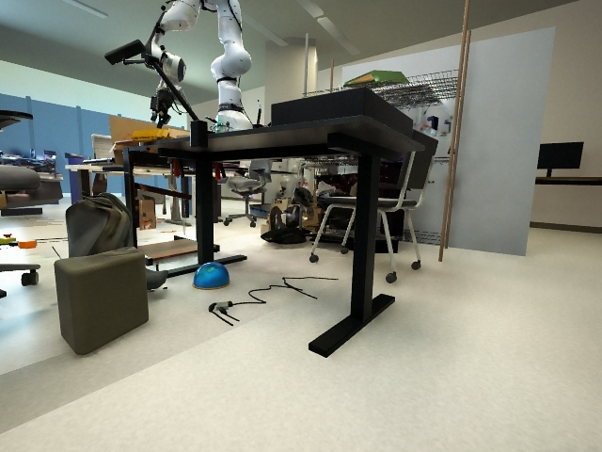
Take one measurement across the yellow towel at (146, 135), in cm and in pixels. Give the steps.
Actual size: about 17.3 cm
Opposite edges: (131, 136), (169, 134)
Size in the image = sqrt((169 - 131)^2 + (136 - 134)^2) = 38 px
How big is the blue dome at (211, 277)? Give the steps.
Actual size: about 14.1 cm
Opposite edges: (211, 261), (211, 289)
Size in the image = 289 - 261 = 28 px
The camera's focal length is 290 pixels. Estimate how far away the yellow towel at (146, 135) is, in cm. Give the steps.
Depth = focal length * actual size / size in the image = 290 * 17.3 / 38 = 132.0 cm
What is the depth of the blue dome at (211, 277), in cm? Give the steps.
Depth = focal length * actual size / size in the image = 290 * 14.1 / 28 = 146.0 cm
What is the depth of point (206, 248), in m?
1.663
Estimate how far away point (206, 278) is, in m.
1.374
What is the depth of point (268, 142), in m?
1.129
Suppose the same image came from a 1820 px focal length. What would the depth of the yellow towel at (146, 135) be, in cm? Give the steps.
Depth = focal length * actual size / size in the image = 1820 * 17.3 / 38 = 828.6 cm
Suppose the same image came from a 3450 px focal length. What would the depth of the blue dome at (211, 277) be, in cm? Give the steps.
Depth = focal length * actual size / size in the image = 3450 * 14.1 / 28 = 1737.3 cm
